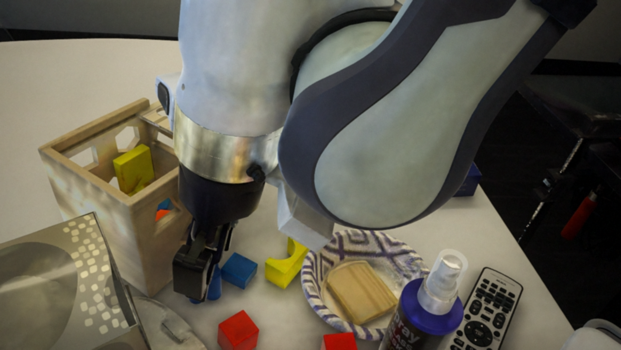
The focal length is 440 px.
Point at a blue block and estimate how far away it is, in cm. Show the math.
Location: (231, 271)
Opposite edges: (224, 263), (253, 278)
Size in pixels = sqrt((253 - 224)^2 + (278 - 263)^2) = 33 px
Actual size ≈ 3.8 cm
Distance = focal length * actual size / size in pixels = 440 * 3.8 / 33 = 50.7 cm
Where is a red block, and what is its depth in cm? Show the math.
Location: (231, 336)
Opposite edges: (217, 329), (258, 329)
Size in pixels = 258 - 217 = 41 px
Actual size ≈ 4.1 cm
Distance = focal length * actual size / size in pixels = 440 * 4.1 / 41 = 44.0 cm
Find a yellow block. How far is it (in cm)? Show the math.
Location: (136, 163)
Opposite edges: (117, 178), (151, 159)
Size in pixels = sqrt((151 - 117)^2 + (178 - 159)^2) = 39 px
Actual size ≈ 4.6 cm
Distance = focal length * actual size / size in pixels = 440 * 4.6 / 39 = 51.9 cm
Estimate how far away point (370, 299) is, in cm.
50.4
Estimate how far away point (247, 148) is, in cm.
31.6
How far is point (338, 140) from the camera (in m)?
0.206
